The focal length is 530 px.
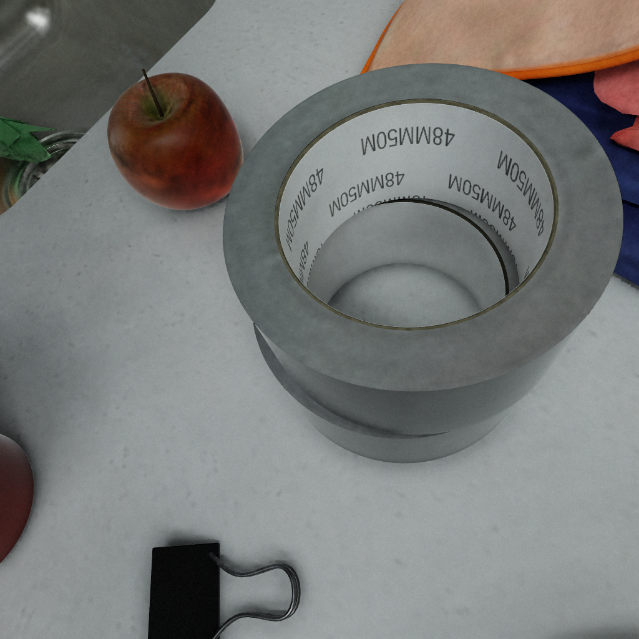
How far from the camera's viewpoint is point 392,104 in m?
0.168

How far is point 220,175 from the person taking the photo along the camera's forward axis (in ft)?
0.887

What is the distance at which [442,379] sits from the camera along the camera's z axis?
129 mm

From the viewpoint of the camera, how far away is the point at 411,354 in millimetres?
133

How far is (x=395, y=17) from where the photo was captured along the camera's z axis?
1.030 ft

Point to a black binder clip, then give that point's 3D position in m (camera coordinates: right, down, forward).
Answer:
(192,602), at (-0.050, 0.111, 0.207)

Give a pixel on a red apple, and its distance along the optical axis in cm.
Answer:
(170, 145), 24.9 cm

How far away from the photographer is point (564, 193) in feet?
0.473

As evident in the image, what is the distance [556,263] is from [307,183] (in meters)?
0.083

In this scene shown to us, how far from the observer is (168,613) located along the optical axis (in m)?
0.203

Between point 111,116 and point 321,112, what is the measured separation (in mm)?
140

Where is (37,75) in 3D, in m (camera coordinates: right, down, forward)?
(-0.328, -0.284, 0.613)

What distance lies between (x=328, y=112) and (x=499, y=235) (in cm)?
7.8

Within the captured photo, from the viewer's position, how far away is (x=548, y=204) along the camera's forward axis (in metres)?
0.149

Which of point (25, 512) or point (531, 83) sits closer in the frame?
point (25, 512)

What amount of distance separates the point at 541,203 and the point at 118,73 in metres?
0.575

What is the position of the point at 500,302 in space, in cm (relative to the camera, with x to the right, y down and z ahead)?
(4.6, -0.4, 13.4)

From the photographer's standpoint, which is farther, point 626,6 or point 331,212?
point 626,6
